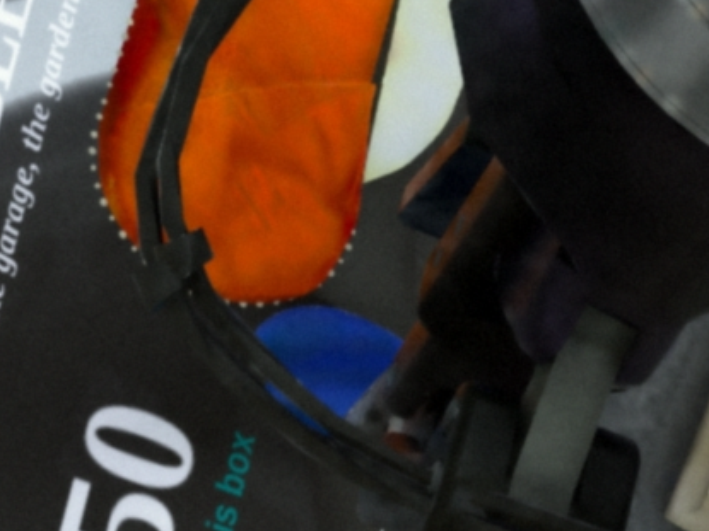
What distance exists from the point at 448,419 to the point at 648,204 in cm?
5.8

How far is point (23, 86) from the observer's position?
74.2 cm

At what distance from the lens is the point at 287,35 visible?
0.762 metres

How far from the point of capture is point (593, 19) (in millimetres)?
543

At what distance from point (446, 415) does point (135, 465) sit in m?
0.120

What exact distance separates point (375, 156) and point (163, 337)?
54mm

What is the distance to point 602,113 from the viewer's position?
56.6 centimetres

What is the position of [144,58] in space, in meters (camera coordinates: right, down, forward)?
(-0.036, -0.035, 0.754)

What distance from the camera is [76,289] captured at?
734 mm

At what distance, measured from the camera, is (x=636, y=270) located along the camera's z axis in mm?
591

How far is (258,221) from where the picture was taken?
74.8 cm

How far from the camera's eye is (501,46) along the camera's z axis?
585mm

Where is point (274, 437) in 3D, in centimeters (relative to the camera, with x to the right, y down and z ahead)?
(-1.3, 2.9, 74.1)

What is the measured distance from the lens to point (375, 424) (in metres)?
0.696

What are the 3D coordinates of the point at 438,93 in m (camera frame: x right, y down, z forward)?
(0.015, -0.030, 0.772)
